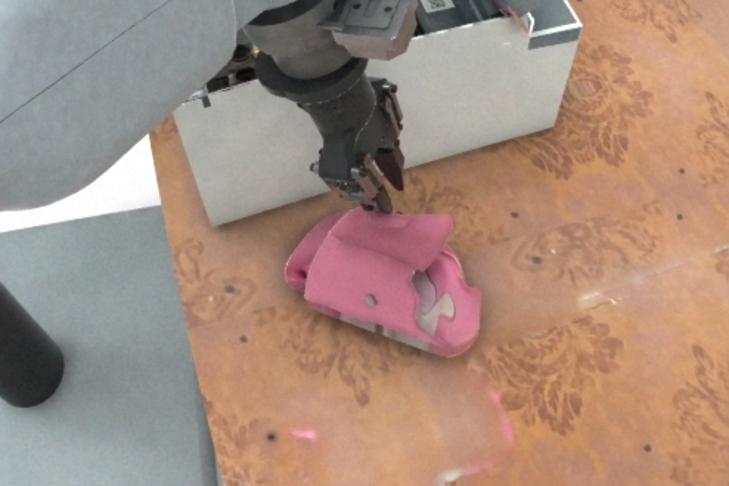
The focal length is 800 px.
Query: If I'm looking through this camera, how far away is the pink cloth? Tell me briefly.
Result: The camera is 27.5 in from the pink cloth.
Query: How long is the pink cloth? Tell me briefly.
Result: It's 7.0 in long.
